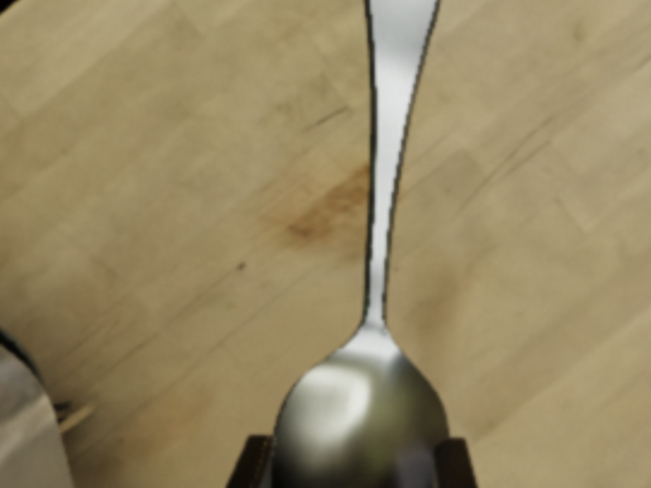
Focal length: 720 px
Q1. Could you estimate how far point (325,402) is from the camera?
A1. 13.4cm

Q2. Is point (267,443) more in the foreground than point (385,222)? Reply YES or NO.
A2. YES

Q3. What's the as-the-crow-flies distance from point (239,484) to point (392,131)?
A3. 8.6cm

Q4. What's the distance from my viewpoint to point (239,484)?
A4. 12.3cm

Q5. How much distance separates the camera from point (392,131)?
A5. 16.8cm

Q6. Tell me how far it is between point (431,393) and point (375,34).
A6. 9.0cm

Q7. What's the depth of point (431,393) in this frame?
A7. 13.9cm

